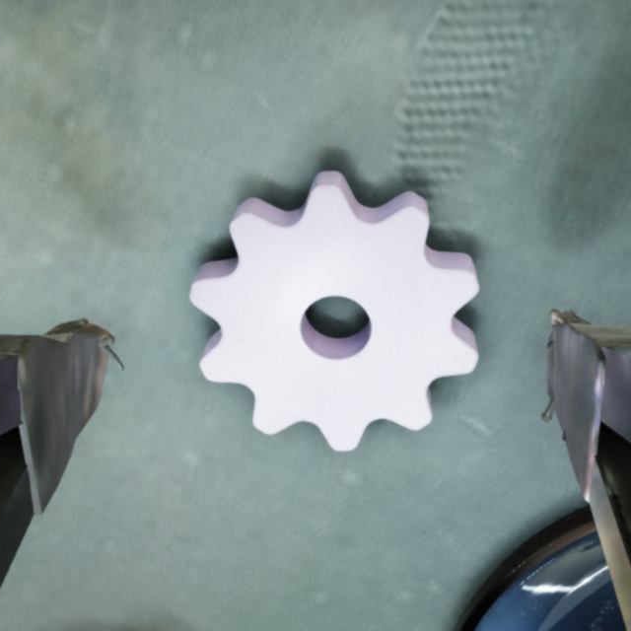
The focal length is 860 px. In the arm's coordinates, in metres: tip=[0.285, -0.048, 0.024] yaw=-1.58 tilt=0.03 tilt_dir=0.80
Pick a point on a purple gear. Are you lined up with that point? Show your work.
Purple gear: pixel (278, 344)
Spot straight below the gripper: (340, 285)
Offset right in the picture ~ -0.011 m
Offset up in the picture ~ -0.008 m
Picture right, in the arm's axes = (cos(yaw), sin(yaw)) = (cos(-1.58), sin(-1.58)) = (-0.009, -1.000)
Picture up, in the arm's axes = (-sin(yaw), cos(yaw)) = (1.000, -0.009)
Move = offset right * picture right + offset up * picture up = -0.011 * (-0.009, -1.000) + (-0.008) * (1.000, -0.009) = (-0.008, 0.011) m
Goal = tip + move = (0.285, -0.048) + (-0.008, 0.011) = (0.277, -0.037) m
Length of the move = sqrt((-0.008)**2 + 0.011**2) = 0.014 m
Lined up (within 0.02 m)? 0.014 < 0.02, so yes
